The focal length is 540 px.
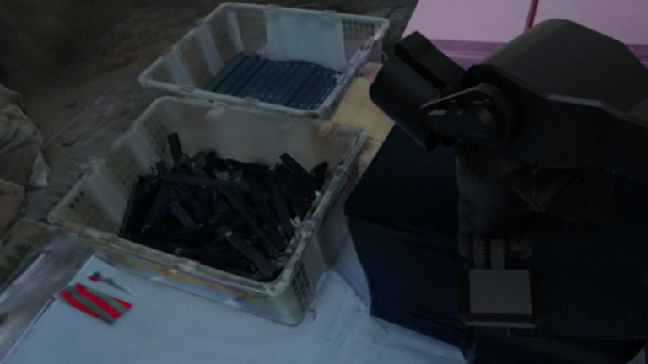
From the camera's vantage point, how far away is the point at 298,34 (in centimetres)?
133.1

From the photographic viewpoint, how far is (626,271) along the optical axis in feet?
1.56

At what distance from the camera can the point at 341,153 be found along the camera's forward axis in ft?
3.32

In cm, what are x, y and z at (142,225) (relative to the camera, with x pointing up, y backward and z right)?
(-8.3, -103.3, -34.6)

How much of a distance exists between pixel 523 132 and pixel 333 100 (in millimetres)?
761

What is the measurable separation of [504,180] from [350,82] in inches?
31.90

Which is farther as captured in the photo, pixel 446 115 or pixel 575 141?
pixel 446 115

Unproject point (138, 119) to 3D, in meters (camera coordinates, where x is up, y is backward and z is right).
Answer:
(0.127, -1.097, -0.374)

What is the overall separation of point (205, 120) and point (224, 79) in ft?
0.99

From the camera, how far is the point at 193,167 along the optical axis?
1.05 meters

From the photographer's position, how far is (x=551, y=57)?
277 mm

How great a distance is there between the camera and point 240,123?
107.4cm

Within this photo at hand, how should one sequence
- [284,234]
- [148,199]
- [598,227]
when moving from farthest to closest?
[148,199] > [284,234] > [598,227]

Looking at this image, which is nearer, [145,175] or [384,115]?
[384,115]

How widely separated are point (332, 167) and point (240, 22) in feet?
1.86

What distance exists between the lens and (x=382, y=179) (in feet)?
2.22

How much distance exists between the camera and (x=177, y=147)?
3.552 ft
